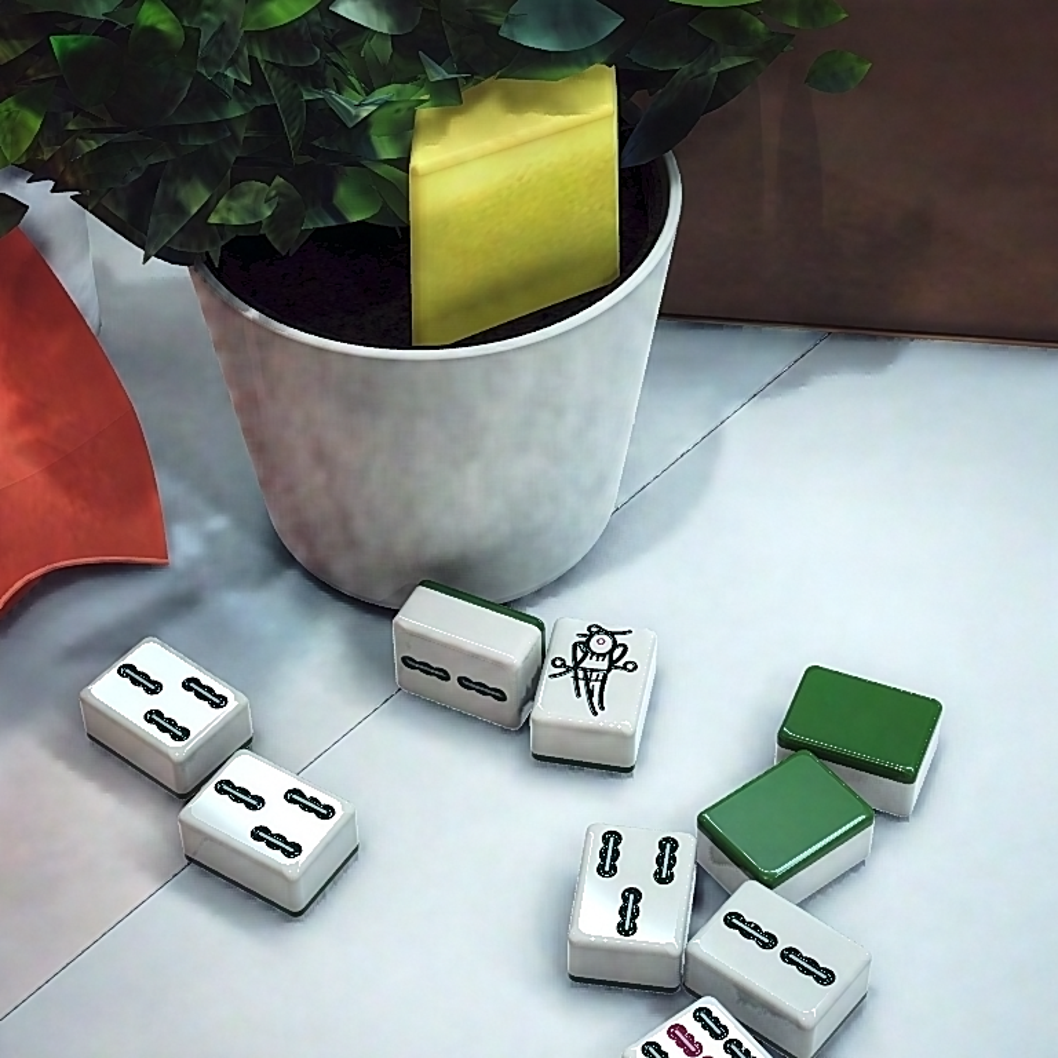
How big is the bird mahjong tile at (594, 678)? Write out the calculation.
Physical size ~ 4.7 cm
Edge pixels: (582, 767), (603, 622)
Size in pixels = sqrt((603 - 582)**2 + (767 - 622)**2) = 147 px
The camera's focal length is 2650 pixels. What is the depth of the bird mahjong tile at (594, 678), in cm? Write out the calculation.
Distance from the camera = focal length * physical size / size in pixels = 2650 * 4.7 / 147 = 84.7 cm
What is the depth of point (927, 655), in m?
0.861
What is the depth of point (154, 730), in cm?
81.1
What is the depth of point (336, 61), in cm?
79.4
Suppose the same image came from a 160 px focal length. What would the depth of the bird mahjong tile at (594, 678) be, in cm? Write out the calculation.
Distance from the camera = focal length * physical size / size in pixels = 160 * 4.7 / 147 = 5.1 cm
